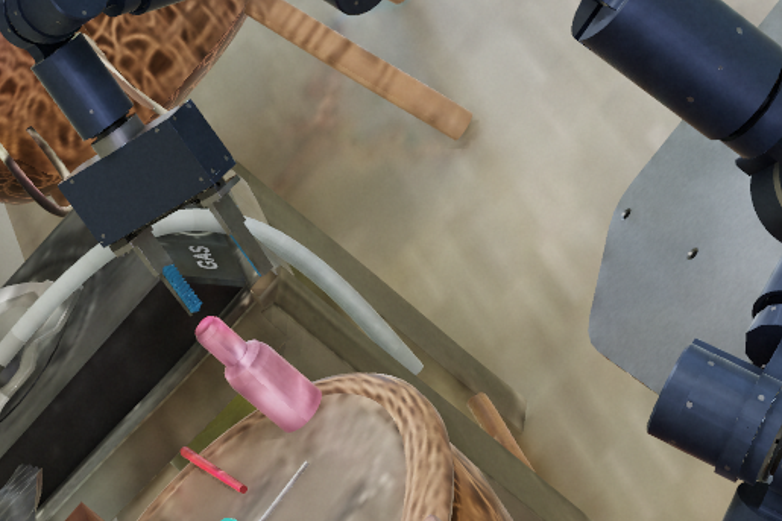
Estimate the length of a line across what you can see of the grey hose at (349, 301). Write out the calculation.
Actual size: about 22.7 cm
Endpoints: (256, 220), (423, 366)
Size in pixels = sqrt((423 - 256)^2 + (366 - 220)^2) = 222 px
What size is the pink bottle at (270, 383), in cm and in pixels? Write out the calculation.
Actual size: about 11.1 cm
Endpoints: (222, 343), (311, 417)
Size in pixels = sqrt((311 - 222)^2 + (417 - 343)^2) = 116 px
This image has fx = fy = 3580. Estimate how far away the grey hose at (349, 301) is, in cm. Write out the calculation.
Depth = focal length * actual size / size in pixels = 3580 * 22.7 / 222 = 366.1 cm
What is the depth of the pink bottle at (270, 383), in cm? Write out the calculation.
Depth = focal length * actual size / size in pixels = 3580 * 11.1 / 116 = 342.6 cm
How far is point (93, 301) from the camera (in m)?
3.544
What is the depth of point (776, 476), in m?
2.292
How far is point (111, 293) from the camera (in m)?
3.521
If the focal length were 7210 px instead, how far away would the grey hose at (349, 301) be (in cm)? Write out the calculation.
Depth = focal length * actual size / size in pixels = 7210 * 22.7 / 222 = 737.2 cm
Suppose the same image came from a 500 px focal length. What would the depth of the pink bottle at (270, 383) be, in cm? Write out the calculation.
Depth = focal length * actual size / size in pixels = 500 * 11.1 / 116 = 47.8 cm
